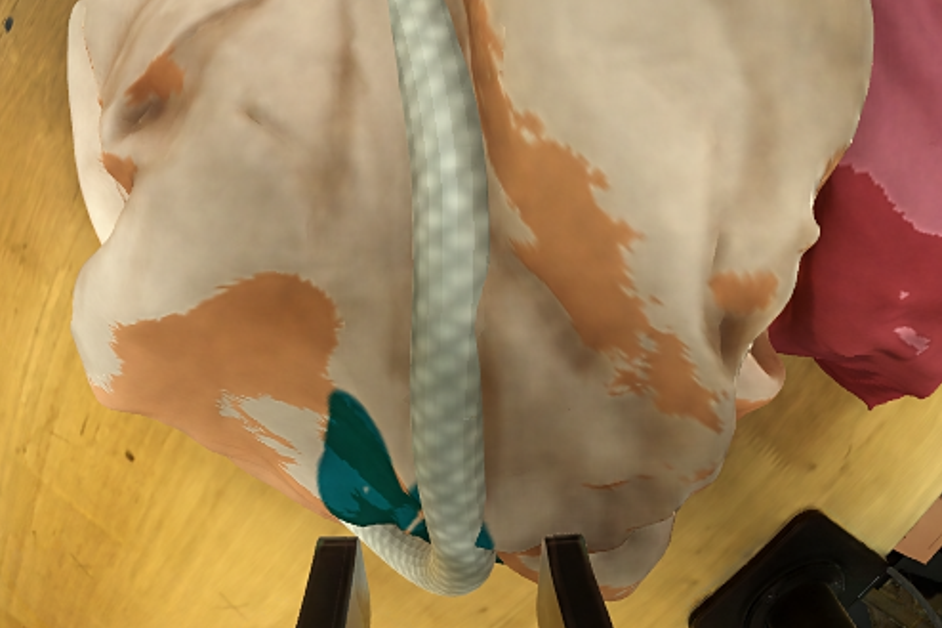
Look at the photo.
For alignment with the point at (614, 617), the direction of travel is right.
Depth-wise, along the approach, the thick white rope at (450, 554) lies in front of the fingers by 0.6 centimeters.
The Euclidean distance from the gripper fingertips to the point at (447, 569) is 1.2 centimeters.
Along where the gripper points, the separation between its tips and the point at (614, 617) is 9.0 centimeters.
